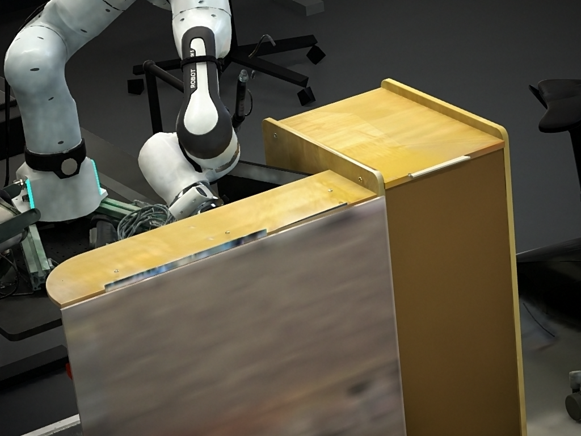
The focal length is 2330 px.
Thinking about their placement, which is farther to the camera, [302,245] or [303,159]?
[303,159]

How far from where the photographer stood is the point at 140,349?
3878mm

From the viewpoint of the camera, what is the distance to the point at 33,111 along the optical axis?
455.5 cm

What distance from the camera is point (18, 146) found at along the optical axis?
5151 mm

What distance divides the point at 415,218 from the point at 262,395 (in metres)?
0.42

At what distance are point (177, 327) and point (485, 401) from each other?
725 millimetres

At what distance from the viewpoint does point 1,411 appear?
5.56 m

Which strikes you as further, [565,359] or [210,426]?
[565,359]

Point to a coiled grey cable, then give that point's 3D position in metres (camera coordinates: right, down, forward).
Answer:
(170, 219), at (-0.234, 0.003, 4.548)

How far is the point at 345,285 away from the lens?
4071mm

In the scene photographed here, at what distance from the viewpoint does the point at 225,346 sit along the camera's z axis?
3.97 m

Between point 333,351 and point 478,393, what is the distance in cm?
36.6

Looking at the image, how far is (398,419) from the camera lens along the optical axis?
4.23 metres

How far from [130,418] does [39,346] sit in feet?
6.48

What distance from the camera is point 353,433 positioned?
4.18 m

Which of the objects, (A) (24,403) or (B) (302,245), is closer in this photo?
(B) (302,245)

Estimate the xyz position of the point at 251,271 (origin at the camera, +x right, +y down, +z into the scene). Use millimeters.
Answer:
(-66, 91, 3952)

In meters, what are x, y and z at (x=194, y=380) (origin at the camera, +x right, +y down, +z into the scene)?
(-0.162, 0.276, 3.957)
